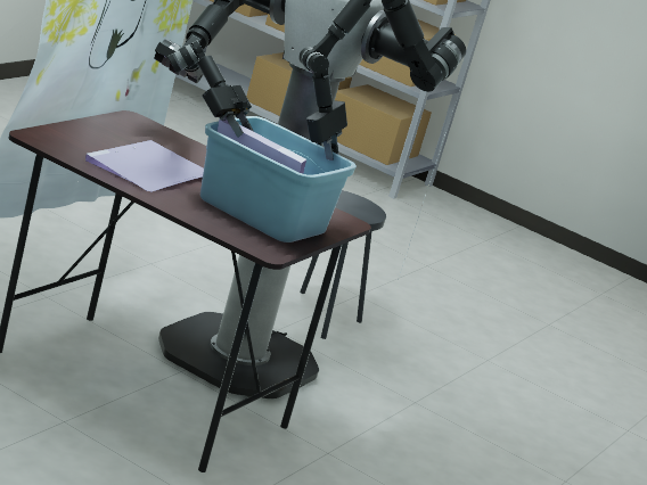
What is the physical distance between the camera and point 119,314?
5.495 meters

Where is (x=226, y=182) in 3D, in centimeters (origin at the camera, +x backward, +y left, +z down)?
(-455.4, 28.3, -17.4)

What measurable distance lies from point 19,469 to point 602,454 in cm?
213.7

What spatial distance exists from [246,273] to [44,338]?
2.302ft

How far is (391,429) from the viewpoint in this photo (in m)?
5.242

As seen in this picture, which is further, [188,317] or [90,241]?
[90,241]

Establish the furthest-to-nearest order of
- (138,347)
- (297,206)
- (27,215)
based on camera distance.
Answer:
1. (138,347)
2. (27,215)
3. (297,206)

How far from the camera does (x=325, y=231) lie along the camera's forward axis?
464.0 centimetres

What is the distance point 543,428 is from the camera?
219.04 inches

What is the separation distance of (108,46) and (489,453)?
1849mm

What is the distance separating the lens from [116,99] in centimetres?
515.0

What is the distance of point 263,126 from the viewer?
4758mm

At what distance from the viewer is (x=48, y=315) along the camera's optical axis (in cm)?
534.1

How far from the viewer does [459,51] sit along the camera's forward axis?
4.814 meters

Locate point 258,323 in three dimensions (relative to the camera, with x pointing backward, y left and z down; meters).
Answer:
(-5.289, 0.222, 0.276)

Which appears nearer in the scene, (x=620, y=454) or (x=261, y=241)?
(x=261, y=241)

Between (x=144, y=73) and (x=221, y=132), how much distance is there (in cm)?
75.7
